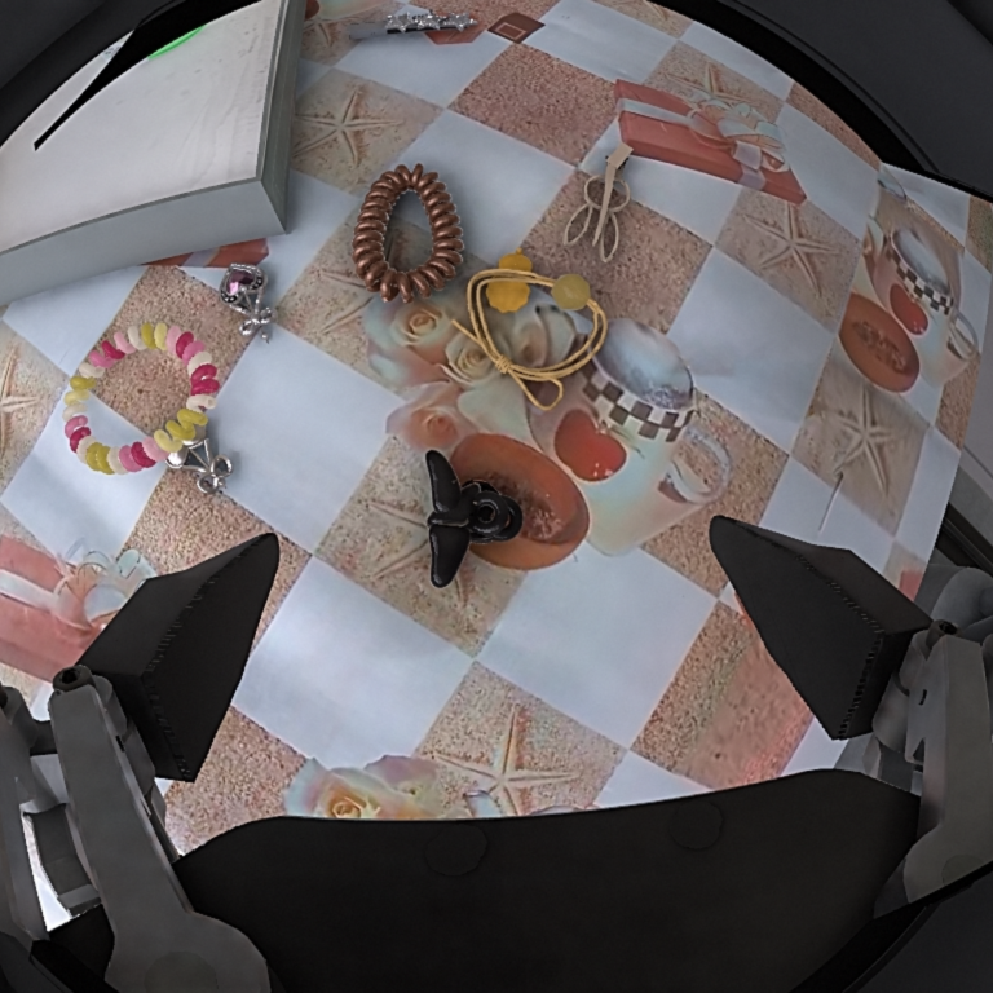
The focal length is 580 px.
- Please report the left/right offset of the silver heart accessory near (251,279) from the gripper.
A) 0.088 m to the right
B) 0.088 m to the left
- B) 0.088 m to the left
- Check: the pink yellow coil bracelet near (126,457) lies to the left of the end effector?
A) Yes
B) No
- A) Yes
- If we only count the gripper's forward direction, how far is the silver heart accessory near (251,279) from the fingertips?
A) 0.104 m
B) 0.213 m
C) 0.898 m
D) 0.438 m
- A) 0.104 m
- What's the approach-axis offset to the pink yellow coil bracelet from the fingertips?
A) 0.063 m
B) 0.042 m
- A) 0.063 m
- Left or right: which way must the jaws travel to line up with the yellow hair tie near (517,268)?
A) right
B) left
- A) right
- The silver star hair clip near (404,20) — how much sideways and how much up or down to line up?
A) 0.033 m to the left, 0.197 m up
B) 0.033 m to the right, 0.197 m down
C) 0.033 m to the right, 0.197 m up
D) 0.033 m to the left, 0.197 m down
- A) 0.033 m to the left, 0.197 m up
- Along the approach direction, how far must the gripper still advance to reach the silver star hair clip near (404,20)?
A) 0.087 m
B) 0.174 m
C) 0.044 m
- B) 0.174 m
